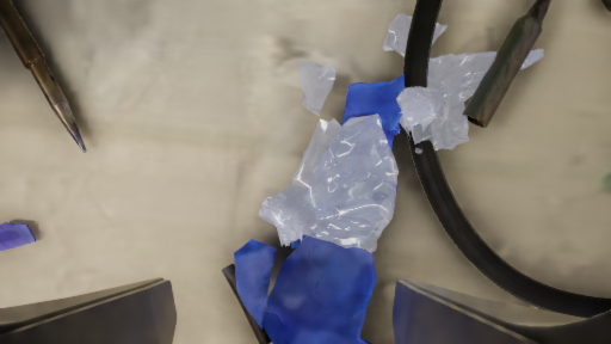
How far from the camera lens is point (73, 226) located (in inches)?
6.24

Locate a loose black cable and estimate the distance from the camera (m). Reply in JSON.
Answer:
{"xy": [559, 300], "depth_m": 0.152}

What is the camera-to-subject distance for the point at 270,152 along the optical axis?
6.25 inches

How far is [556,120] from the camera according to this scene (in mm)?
158

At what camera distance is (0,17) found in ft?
0.510

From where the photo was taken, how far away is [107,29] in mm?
161

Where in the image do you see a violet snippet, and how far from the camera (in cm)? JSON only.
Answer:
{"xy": [23, 231], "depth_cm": 15.6}

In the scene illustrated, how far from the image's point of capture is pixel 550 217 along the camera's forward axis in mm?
157

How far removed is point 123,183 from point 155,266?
0.072ft

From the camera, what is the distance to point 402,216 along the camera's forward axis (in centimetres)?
15.8

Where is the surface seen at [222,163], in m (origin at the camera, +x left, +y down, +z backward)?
(0.020, -0.002, -0.159)

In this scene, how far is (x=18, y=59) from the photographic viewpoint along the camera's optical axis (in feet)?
0.527

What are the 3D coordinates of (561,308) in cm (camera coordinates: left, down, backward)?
(-6.0, 3.2, -15.3)

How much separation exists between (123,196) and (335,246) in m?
0.054

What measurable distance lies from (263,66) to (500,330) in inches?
4.22

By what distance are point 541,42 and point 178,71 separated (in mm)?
89
